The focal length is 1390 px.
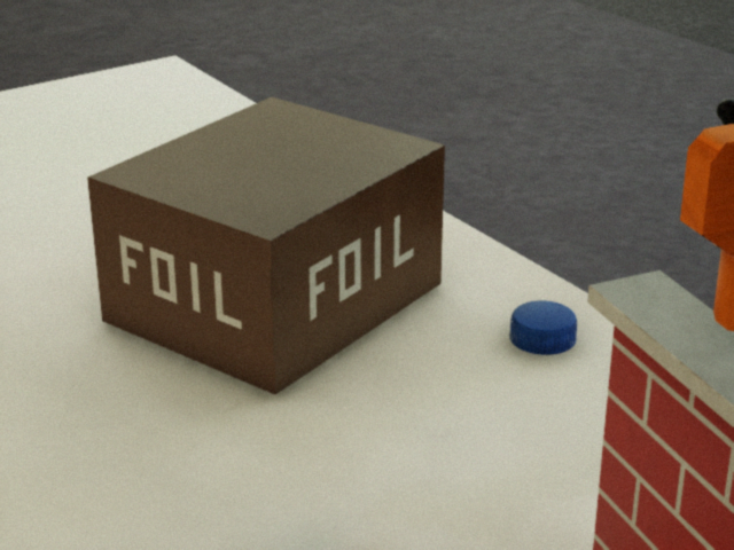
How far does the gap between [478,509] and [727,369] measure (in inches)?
8.38

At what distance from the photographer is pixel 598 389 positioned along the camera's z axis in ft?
2.002

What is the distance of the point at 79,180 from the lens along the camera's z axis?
81.0cm

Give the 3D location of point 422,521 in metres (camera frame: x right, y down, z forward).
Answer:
(0.021, 0.094, 0.527)

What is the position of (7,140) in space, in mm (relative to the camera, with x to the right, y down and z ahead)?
(-224, -84, 864)

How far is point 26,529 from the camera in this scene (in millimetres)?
523

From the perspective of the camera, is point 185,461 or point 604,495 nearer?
point 604,495

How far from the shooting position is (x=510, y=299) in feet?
2.238

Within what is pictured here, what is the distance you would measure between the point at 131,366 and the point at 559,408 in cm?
19.2

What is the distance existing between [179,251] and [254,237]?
0.048 metres

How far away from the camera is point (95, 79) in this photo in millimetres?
962

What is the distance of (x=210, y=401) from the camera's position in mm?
601

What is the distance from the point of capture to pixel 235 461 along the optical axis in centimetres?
56.2

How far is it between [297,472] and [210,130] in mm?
198

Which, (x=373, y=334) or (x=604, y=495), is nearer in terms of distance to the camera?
(x=604, y=495)

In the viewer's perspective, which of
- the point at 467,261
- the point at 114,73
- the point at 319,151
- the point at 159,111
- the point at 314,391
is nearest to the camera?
the point at 314,391

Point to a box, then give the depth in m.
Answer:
[232, 252], 0.585 m

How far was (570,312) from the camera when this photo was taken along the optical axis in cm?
64.5
